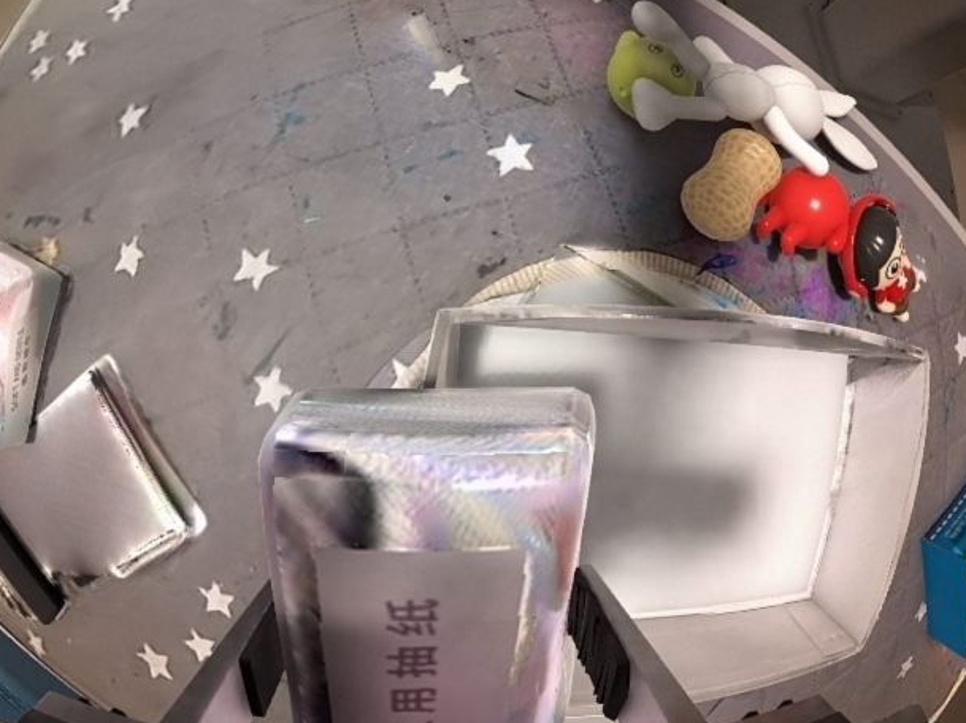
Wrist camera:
Operator: The black remote control seen at <30, 576>: left or right of the hand?
Robot: left
Operator: lateral/vertical alignment correction for the white plush rabbit seen at <730, 86>
Robot: right by 14.5 cm and up by 20.4 cm
Operator: How far in front of the end effector tip, along its axis, is the black remote control seen at <30, 576>?
Robot: 11.5 cm
Operator: If the gripper moves 3 cm in the direction it points, is it still short of the white plush rabbit seen at <730, 86>, or not?
Robot: yes
Operator: Looking through the gripper camera, what's the vertical distance between the gripper's aim line and the black remote control seen at <30, 576>?
Robot: down by 9.5 cm
